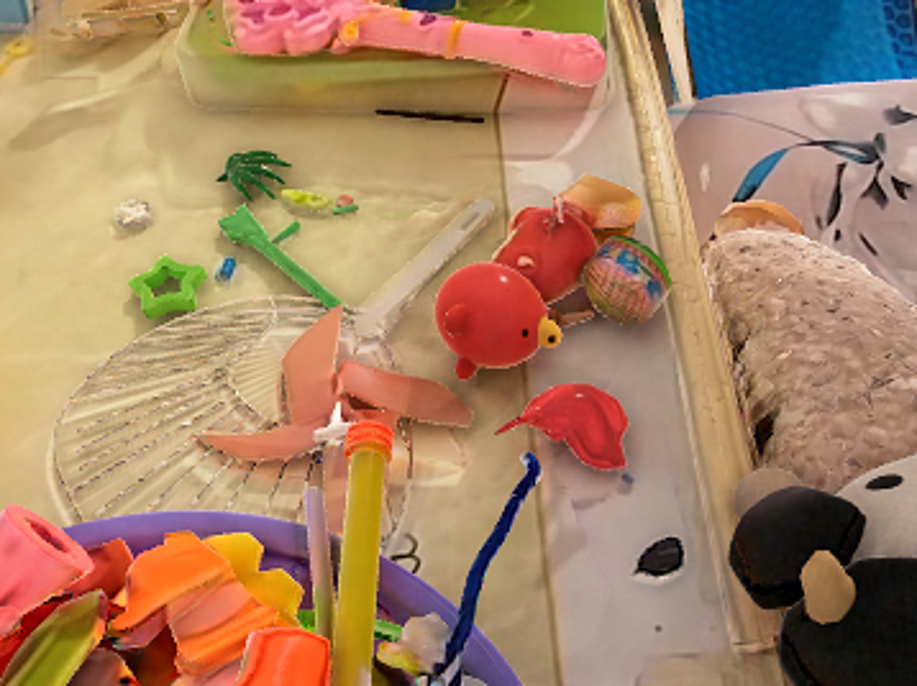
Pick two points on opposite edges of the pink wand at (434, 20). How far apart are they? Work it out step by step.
Real span ≈ 26.0 cm
Endpoints: (223, 0), (593, 36)
Apparent span = √((593 − 223)² + (36 − 0)²) = 372 px
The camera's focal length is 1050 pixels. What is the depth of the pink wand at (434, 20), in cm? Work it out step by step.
Depth = focal length × real span / apparent span = 1050 × 26.0 / 372 = 73.4 cm
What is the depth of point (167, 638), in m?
0.415
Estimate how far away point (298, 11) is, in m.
0.717
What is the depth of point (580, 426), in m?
0.582
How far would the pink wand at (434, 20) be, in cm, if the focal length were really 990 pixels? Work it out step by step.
Depth = focal length × real span / apparent span = 990 × 26.0 / 372 = 69.2 cm
